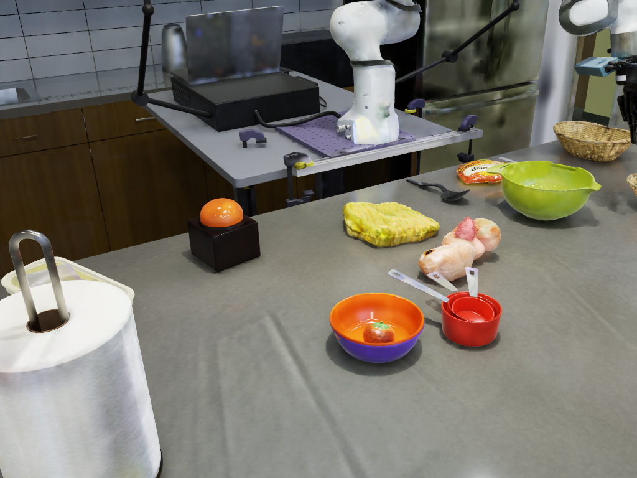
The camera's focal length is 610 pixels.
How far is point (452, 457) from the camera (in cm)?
71.7
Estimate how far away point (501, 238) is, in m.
1.238
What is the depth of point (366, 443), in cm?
74.1
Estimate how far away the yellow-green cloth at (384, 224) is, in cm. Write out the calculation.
Real size ~ 19.5 cm
Endpoints: (344, 224), (439, 224)
Apparent size = 439 - 344 = 95 px
Distance = focal length * real size / apparent size = 610 * 19.5 / 95 = 125.2 cm
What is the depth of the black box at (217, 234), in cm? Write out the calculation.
Real size ~ 14.2 cm
Endpoints: (190, 245), (255, 220)
Apparent size = sqrt((255 - 190)**2 + (245 - 220)**2) = 70 px
Distance = focal length * real size / apparent size = 610 * 14.2 / 70 = 123.7 cm
